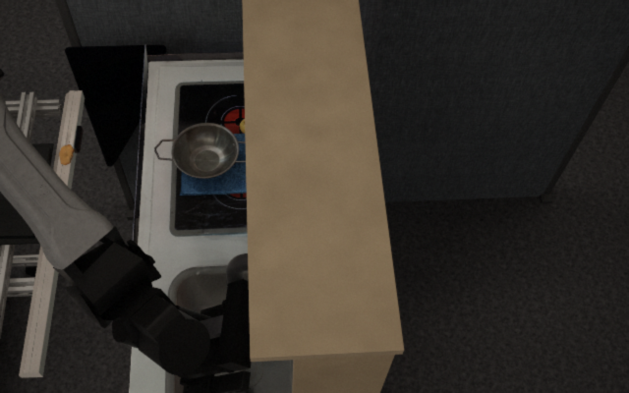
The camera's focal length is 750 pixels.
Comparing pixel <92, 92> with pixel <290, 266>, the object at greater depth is pixel <92, 92>.
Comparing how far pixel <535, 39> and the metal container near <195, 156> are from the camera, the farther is pixel <535, 39>.
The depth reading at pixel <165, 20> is 127 centimeters.
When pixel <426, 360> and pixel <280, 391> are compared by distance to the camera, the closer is pixel <280, 391>.
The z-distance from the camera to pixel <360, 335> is 55 centimeters.
